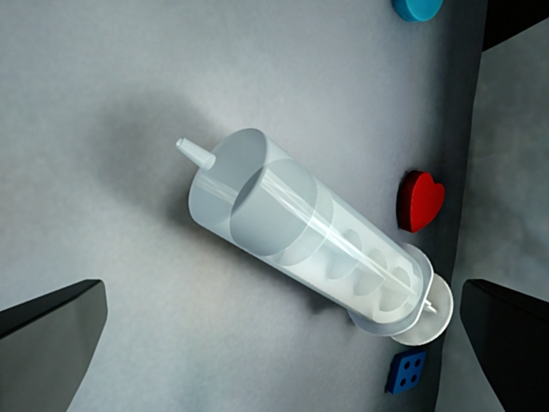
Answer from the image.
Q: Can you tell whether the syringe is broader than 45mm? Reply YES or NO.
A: YES
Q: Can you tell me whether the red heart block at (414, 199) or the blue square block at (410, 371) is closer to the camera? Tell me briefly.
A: Looks like the red heart block.
